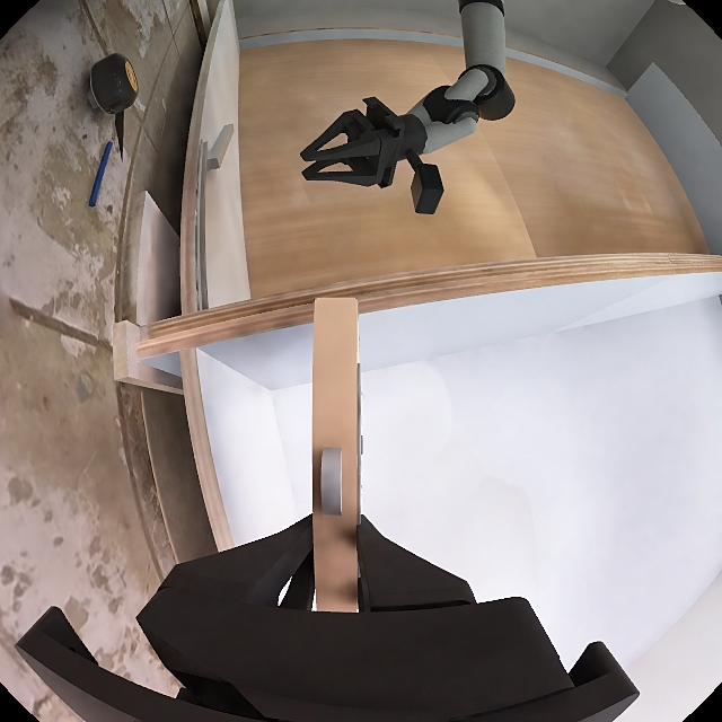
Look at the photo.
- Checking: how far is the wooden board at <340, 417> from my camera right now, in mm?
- about 107 mm
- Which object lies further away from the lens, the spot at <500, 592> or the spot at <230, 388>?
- the spot at <500, 592>
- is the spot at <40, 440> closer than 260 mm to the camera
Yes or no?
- yes
